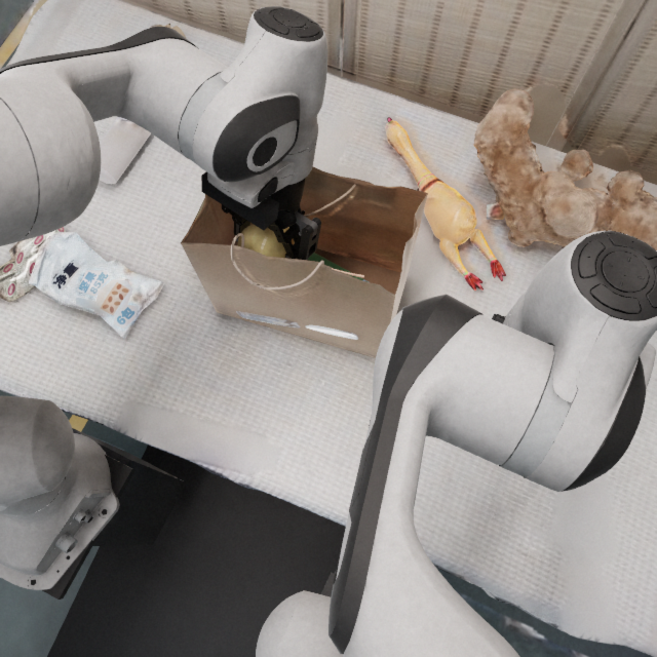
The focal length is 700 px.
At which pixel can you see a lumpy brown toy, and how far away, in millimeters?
[556, 200], 1005 millimeters

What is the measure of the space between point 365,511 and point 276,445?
667 mm

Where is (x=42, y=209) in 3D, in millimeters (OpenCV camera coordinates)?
(-193, -80, 469)

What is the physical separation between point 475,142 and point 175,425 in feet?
2.11

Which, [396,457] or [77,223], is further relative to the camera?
[77,223]

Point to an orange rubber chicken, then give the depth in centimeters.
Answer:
[448,225], 111.1 centimeters

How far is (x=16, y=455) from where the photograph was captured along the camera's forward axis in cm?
67.0

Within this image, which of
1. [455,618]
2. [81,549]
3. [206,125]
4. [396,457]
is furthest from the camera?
[81,549]

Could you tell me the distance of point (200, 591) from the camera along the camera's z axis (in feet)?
5.03

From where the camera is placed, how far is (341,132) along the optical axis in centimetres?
122.0

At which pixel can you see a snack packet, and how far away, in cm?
(121, 300), 110.2 cm

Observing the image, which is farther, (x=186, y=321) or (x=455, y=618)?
(x=186, y=321)

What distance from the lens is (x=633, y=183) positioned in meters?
1.04

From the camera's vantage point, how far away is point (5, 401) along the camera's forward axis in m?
0.70

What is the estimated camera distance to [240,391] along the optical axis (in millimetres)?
1085

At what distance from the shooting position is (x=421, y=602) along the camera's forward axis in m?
0.37

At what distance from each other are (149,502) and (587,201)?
0.90 metres

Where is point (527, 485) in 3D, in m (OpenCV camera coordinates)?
(0.298, 0.235, 1.043)

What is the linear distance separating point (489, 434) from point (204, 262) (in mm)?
538

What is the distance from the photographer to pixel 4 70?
536mm
